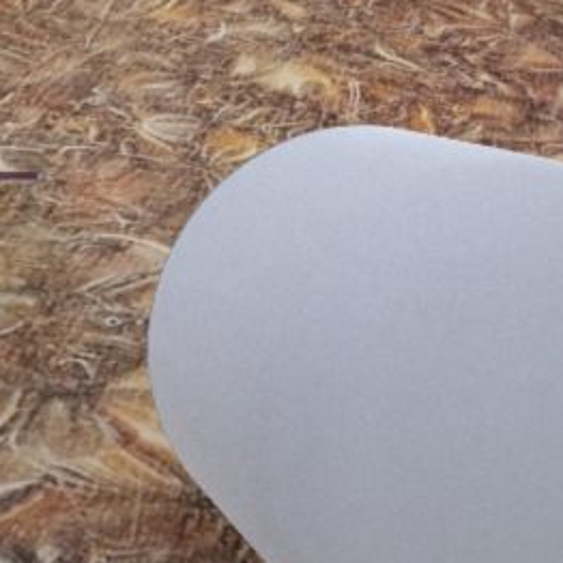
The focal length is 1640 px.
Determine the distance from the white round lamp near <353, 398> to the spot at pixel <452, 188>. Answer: Approximately 5.3 centimetres
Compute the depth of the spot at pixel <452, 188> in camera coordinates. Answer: Approximately 36.7 centimetres
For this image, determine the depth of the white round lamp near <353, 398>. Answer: Approximately 35.6 centimetres
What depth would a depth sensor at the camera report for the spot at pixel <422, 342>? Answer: Approximately 35.6 centimetres
